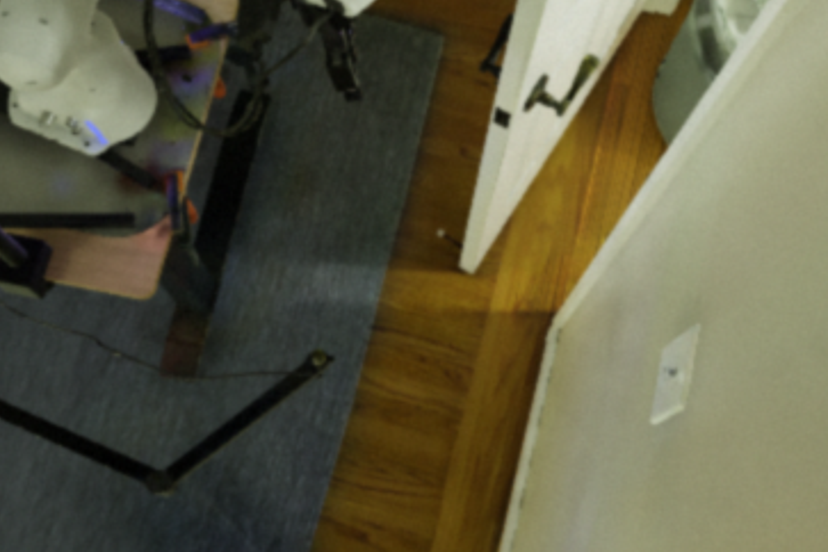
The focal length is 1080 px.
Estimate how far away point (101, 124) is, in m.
1.617
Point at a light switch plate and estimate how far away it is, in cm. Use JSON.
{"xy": [671, 356], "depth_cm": 108.5}
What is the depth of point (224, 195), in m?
2.420
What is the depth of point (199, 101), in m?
1.757
